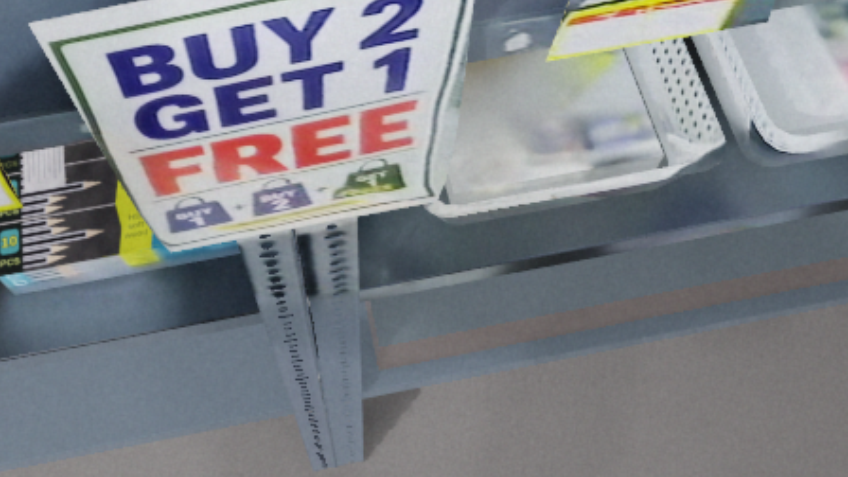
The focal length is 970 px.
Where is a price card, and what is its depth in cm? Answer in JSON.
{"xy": [612, 10], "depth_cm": 52.0}
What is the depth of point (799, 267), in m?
1.18
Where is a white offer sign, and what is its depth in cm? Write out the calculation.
Location: (205, 70)
Edges: (94, 139), (465, 65)
Apparent span = √((465 − 94)² + (139 − 65)²) = 378 px
Real span ≈ 20.5 cm
Depth = focal length × real span / apparent span = 970 × 20.5 / 378 = 52.6 cm
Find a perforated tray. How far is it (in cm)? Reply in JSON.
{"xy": [741, 112], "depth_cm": 90.1}
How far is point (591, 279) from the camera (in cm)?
117.2
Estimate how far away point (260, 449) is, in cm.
165.8
